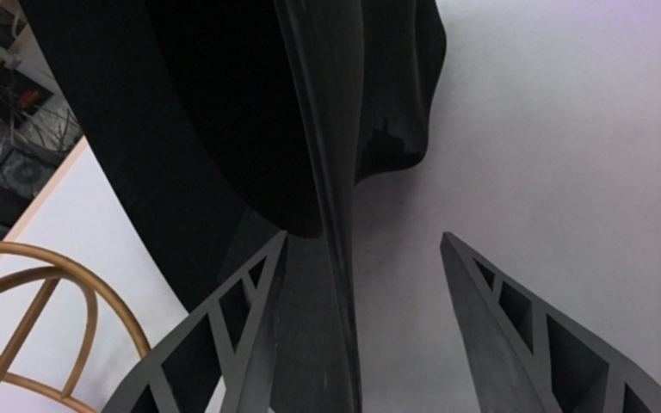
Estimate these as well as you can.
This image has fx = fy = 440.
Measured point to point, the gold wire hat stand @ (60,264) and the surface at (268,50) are 6.8in apart.
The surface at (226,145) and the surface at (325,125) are 8.3in apart.
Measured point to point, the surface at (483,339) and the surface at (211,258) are 8.0in apart.
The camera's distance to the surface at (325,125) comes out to 2.4in.
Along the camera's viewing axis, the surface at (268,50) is 11.0in out.
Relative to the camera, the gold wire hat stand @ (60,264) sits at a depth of 7.5in.
